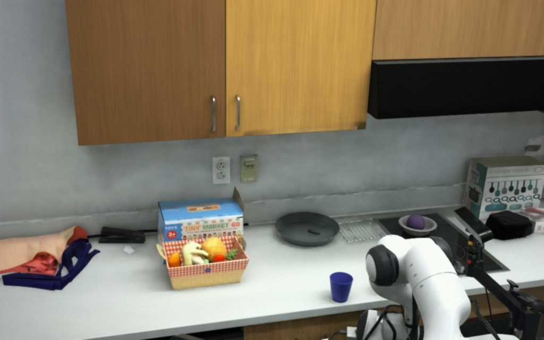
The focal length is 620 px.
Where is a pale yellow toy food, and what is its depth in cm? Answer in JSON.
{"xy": [185, 252], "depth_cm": 202.0}
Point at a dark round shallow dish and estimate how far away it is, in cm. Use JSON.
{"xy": [295, 223], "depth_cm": 250.8}
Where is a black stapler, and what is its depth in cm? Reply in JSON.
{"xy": [130, 234], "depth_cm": 230.7}
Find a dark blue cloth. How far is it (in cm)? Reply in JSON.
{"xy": [79, 249], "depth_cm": 224.5}
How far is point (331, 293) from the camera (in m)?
1.995
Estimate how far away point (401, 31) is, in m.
1.995
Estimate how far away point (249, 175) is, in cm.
243.7
